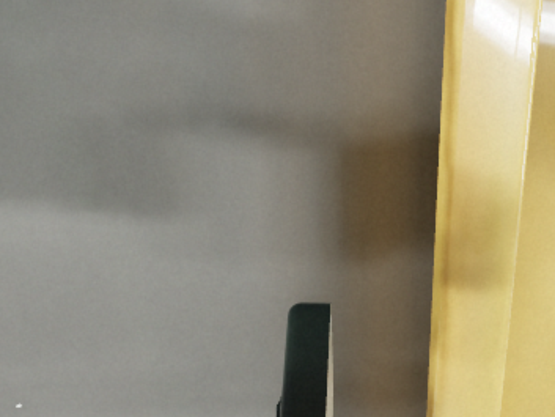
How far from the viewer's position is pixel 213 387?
212mm

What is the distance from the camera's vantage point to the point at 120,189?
0.593 feet

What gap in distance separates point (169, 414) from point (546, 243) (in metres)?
0.09

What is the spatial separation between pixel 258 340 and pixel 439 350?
0.04 meters

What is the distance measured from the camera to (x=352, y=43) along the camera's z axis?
0.584ft

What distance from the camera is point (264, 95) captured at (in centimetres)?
17.9

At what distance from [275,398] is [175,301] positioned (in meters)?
0.04

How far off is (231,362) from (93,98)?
6.9 cm

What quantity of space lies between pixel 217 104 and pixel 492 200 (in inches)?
2.05

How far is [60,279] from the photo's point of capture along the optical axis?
0.614 feet

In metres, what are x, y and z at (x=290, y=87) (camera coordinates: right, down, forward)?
(0.002, -0.022, 0.179)

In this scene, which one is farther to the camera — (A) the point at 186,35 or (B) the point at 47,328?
(B) the point at 47,328

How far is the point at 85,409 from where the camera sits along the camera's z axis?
0.674 feet

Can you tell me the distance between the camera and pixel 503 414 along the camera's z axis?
0.24 metres

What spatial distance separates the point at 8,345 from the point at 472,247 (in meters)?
0.09

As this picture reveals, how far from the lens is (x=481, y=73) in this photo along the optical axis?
0.15m

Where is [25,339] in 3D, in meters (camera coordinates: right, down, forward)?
(-0.048, 0.025, 0.192)

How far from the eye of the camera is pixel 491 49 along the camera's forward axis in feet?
0.48

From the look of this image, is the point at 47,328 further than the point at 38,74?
Yes

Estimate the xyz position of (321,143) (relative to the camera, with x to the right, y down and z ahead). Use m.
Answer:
(0.008, -0.012, 0.187)
